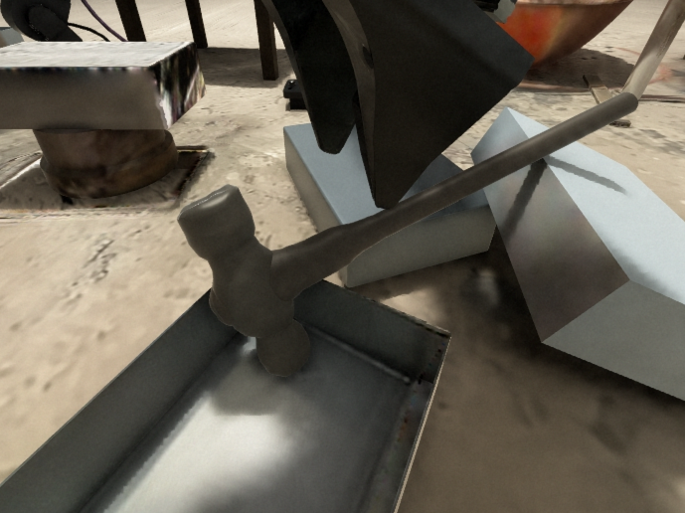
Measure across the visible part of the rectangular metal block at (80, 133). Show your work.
Actual size ≈ 16.7 cm
Opposite edges: (80, 42), (80, 198)
Size in pixels = 198 - 42 = 156 px
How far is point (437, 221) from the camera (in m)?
0.263
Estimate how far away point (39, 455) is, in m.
0.141
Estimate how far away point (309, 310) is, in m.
0.235
